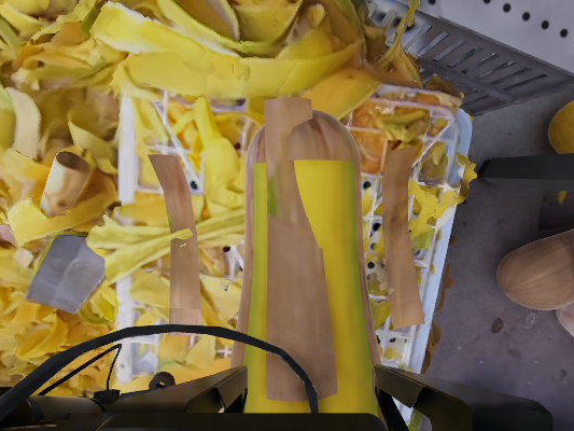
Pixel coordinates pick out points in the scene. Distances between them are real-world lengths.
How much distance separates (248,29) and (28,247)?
1.158 feet

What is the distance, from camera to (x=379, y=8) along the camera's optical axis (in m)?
0.278

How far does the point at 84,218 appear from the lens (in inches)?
12.54

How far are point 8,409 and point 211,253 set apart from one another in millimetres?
196

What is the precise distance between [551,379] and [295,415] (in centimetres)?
88.7

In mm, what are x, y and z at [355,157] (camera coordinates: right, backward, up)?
(50, -194, 42)

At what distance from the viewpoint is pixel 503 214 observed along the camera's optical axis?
55.4 cm

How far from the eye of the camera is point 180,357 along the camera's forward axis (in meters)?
0.303

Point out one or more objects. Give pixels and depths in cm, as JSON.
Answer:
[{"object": "butternut squash", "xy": [325, 177], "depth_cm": 17.9}, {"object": "gray blade", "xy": [59, 286], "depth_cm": 37.1}]

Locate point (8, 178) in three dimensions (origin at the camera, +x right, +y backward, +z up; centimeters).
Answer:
(-33.7, -33.4, 4.5)

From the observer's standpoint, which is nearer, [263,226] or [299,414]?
[299,414]

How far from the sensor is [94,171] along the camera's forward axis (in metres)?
0.307

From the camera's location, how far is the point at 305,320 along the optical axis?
0.172 m

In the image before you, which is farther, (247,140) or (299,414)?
(247,140)

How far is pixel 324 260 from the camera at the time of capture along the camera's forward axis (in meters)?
0.179

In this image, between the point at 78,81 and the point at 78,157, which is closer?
the point at 78,157

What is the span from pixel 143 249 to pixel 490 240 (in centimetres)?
65.1

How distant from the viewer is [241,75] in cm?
24.1
